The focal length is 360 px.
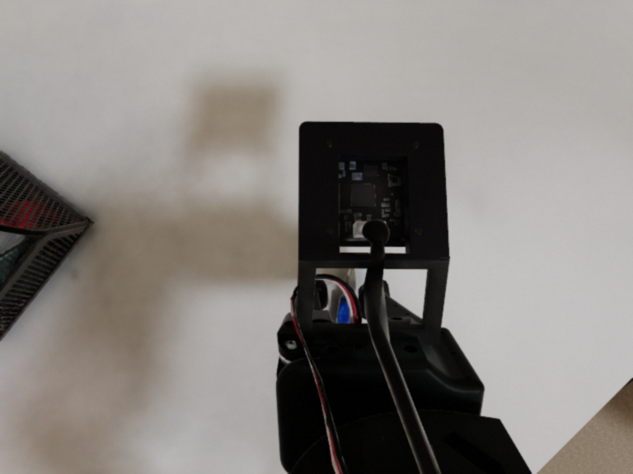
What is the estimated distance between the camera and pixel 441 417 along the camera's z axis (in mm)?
104

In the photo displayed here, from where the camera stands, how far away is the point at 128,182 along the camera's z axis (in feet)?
0.70

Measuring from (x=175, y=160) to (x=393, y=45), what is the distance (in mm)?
141

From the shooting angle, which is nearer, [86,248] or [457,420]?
[457,420]

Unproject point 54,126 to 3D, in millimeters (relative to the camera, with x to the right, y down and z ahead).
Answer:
(-148, -63, 206)

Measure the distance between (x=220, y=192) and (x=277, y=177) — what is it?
35 millimetres

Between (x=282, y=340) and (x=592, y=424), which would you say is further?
(x=592, y=424)

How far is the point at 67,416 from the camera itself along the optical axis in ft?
0.78

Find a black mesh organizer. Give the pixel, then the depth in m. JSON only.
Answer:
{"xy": [58, 235], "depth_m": 0.187}

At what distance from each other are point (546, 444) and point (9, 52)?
16.34 inches

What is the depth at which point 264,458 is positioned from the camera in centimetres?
24.7

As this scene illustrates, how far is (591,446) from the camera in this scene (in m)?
1.12

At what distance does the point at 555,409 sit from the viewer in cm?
25.0

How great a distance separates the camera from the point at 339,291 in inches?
9.03

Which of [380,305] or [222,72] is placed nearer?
[380,305]

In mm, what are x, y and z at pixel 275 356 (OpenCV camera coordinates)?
(-26, 78, 235)

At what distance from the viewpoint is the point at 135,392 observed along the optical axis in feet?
0.77

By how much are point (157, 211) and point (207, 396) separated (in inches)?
4.85
